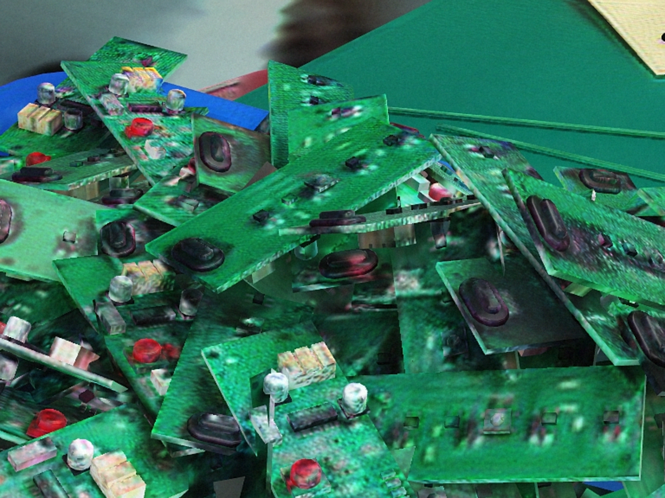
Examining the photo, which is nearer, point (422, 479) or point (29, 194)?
point (422, 479)

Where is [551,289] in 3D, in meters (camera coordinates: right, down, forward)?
(0.046, 0.009, 0.339)

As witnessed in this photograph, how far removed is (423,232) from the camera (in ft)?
1.19

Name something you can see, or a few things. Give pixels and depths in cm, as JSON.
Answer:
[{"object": "green strips", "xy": [620, 130], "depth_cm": 58.1}, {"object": "green circuit board", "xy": [247, 240], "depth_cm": 36.9}]

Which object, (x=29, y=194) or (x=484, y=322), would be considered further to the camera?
(x=29, y=194)

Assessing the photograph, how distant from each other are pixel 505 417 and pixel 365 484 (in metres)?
0.03

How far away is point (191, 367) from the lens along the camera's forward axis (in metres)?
0.36

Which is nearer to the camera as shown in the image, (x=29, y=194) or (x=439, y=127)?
(x=29, y=194)

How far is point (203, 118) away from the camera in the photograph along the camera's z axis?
0.43m

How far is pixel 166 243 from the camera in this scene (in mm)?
371

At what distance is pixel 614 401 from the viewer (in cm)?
32.9

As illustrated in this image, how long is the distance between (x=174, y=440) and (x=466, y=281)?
7.1 cm

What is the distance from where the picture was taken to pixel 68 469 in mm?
338

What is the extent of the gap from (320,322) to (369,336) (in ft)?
0.05

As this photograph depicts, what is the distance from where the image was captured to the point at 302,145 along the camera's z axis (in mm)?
414

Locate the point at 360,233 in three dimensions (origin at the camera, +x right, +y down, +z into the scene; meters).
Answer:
(0.006, -0.003, 0.358)

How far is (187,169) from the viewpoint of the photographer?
1.395 ft

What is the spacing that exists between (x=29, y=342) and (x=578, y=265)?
0.442 feet
